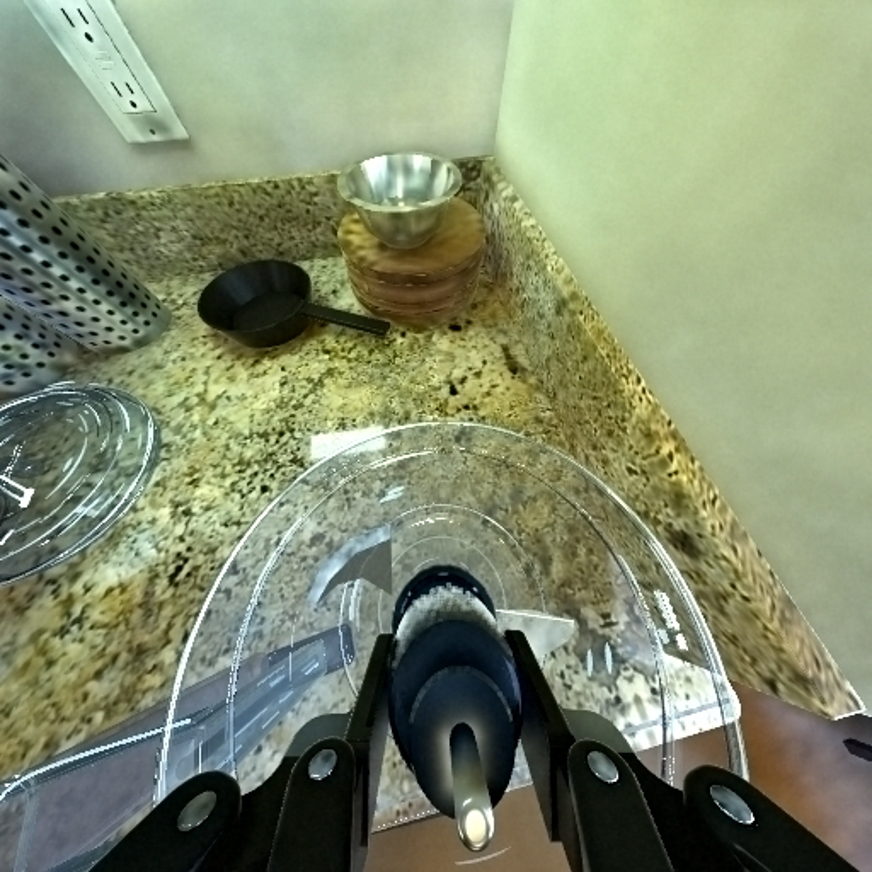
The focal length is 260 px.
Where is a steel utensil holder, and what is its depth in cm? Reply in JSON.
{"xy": [65, 275], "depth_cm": 28.1}
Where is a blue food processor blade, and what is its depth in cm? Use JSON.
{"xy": [443, 632], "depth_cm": 7.0}
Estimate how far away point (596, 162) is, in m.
0.215
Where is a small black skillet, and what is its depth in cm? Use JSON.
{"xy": [239, 310], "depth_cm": 38.6}
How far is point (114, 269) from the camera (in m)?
0.318
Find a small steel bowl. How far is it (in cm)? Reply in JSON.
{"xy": [424, 184], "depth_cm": 32.7}
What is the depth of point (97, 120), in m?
0.291
